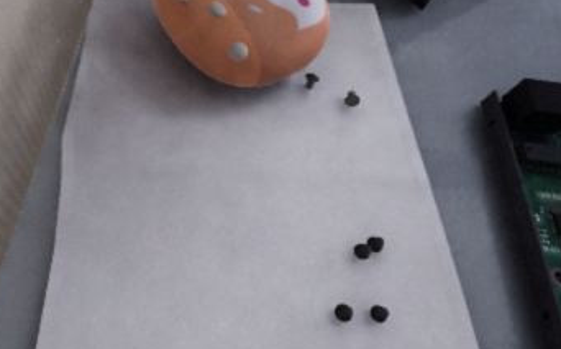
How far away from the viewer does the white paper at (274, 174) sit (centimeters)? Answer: About 15.3 centimeters.
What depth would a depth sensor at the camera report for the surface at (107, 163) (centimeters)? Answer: About 13.7 centimeters.
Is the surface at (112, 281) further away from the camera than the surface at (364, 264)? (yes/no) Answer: No.
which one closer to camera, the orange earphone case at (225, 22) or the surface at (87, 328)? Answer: The surface at (87, 328).
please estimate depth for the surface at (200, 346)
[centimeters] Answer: About 12.2 centimeters.
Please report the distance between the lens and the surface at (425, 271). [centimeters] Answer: About 15.3 centimeters.
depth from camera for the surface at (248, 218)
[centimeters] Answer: About 14.3 centimeters.
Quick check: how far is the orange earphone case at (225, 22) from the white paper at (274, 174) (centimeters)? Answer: About 5.7 centimeters.
